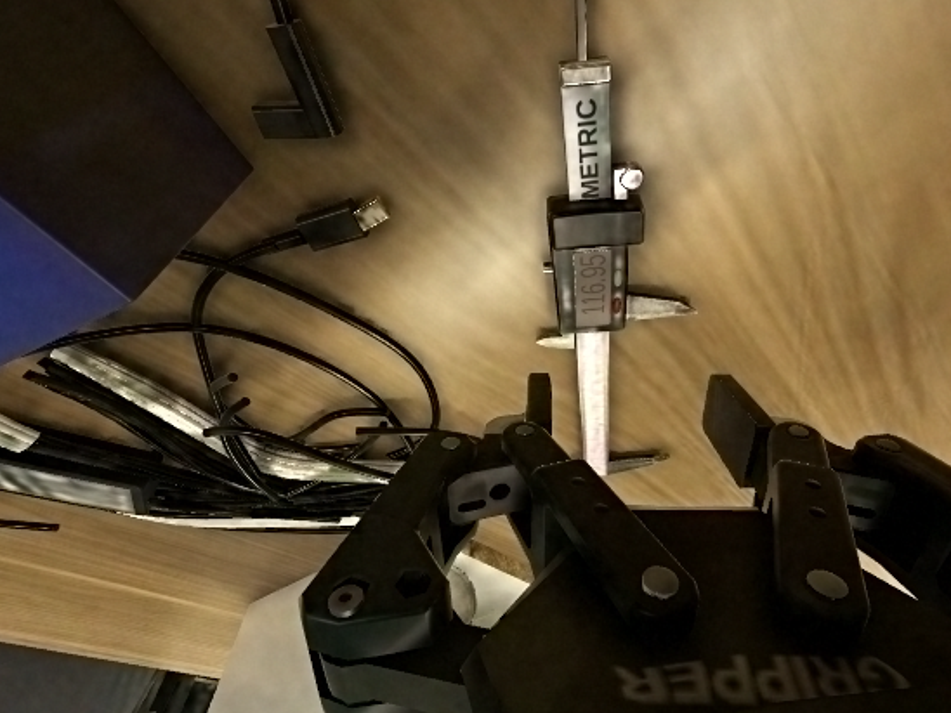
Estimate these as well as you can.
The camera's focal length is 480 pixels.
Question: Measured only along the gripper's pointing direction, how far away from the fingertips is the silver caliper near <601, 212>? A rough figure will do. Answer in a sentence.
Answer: The forward distance from the fingertips along the gripper's axis to the silver caliper near <601, 212> is 3 cm.

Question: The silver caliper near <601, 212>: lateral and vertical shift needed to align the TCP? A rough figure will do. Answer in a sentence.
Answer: For a straight-on approach to the silver caliper near <601, 212>, shift the end effector 1 cm to the left and 6 cm up.

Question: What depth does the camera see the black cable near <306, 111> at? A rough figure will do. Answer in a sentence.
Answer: Looking through the camera, the black cable near <306, 111> is about 16 cm away.

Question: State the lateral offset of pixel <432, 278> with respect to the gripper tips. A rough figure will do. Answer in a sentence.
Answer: Laterally, pixel <432, 278> lies away from the gripper tips by 8 cm to the left.

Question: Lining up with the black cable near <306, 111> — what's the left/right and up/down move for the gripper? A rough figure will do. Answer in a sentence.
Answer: The alignment correction needed for the black cable near <306, 111> in the end effector's frame is 11 cm to the left and 9 cm up.

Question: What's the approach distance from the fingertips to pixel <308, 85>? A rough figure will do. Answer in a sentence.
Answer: Along where the gripper points, the separation between its tips and pixel <308, 85> is 2 cm.

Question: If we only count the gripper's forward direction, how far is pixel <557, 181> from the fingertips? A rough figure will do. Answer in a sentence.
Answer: Depth-wise, along the approach, pixel <557, 181> lies in front of the fingers by 4 cm.

